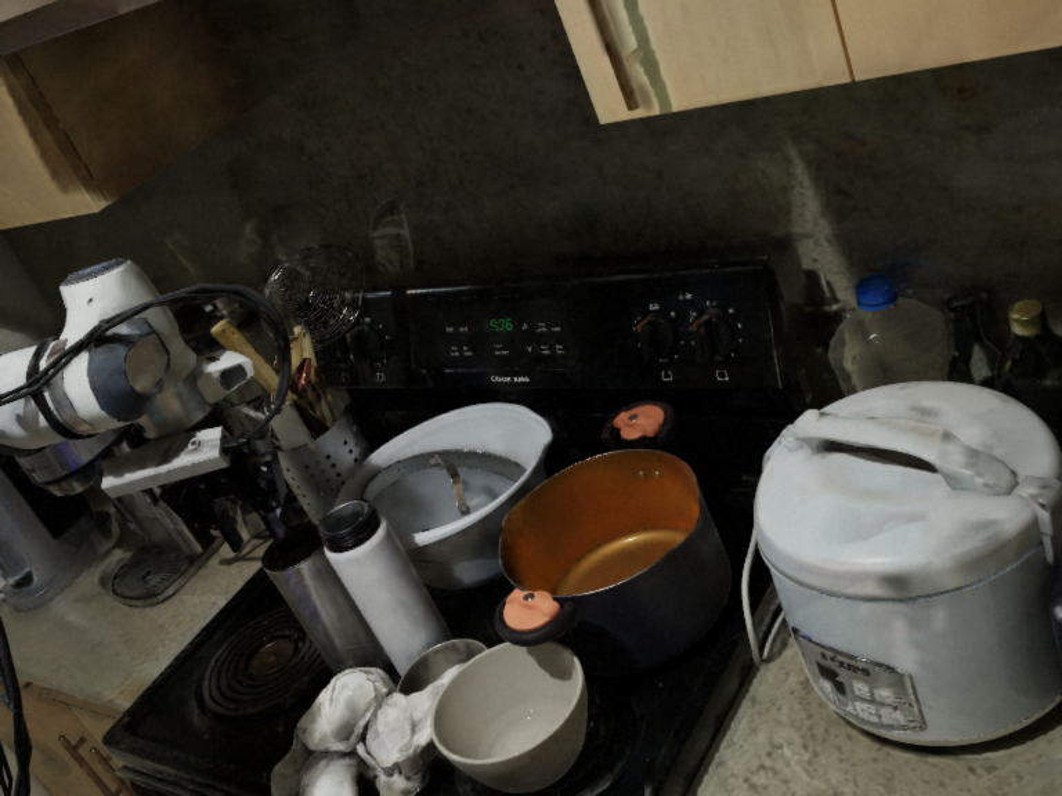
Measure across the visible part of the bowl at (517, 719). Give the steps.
True size ≈ 15.7 cm
Edges: (430, 716), (587, 716)
Apparent size = 587 − 430 = 157 px
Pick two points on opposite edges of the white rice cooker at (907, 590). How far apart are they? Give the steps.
True size ≈ 32.4 cm
Edges: (907, 383), (907, 743)
Apparent size = 743 − 383 = 360 px
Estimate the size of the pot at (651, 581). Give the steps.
True size ≈ 23.2 cm
Edges: (510, 583), (709, 511)
Apparent size = √((709 − 510)² + (583 − 511)²) = 212 px
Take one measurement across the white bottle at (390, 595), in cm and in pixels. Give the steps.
True size ≈ 19.4 cm
Edges: (337, 506), (424, 652)
Apparent size = √((424 − 337)² + (652 − 506)²) = 170 px
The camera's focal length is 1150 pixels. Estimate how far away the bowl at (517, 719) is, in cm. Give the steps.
Depth = focal length × true size / apparent size = 1150 × 15.7 / 157 = 115.0 cm
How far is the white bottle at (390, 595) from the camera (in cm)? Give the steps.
Depth = focal length × true size / apparent size = 1150 × 19.4 / 170 = 131.2 cm
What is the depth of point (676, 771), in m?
1.084
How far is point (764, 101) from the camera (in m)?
1.218
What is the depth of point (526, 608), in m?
1.113
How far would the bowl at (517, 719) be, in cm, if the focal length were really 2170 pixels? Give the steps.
Depth = focal length × true size / apparent size = 2170 × 15.7 / 157 = 217.0 cm
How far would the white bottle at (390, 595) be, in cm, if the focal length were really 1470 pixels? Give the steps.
Depth = focal length × true size / apparent size = 1470 × 19.4 / 170 = 167.8 cm
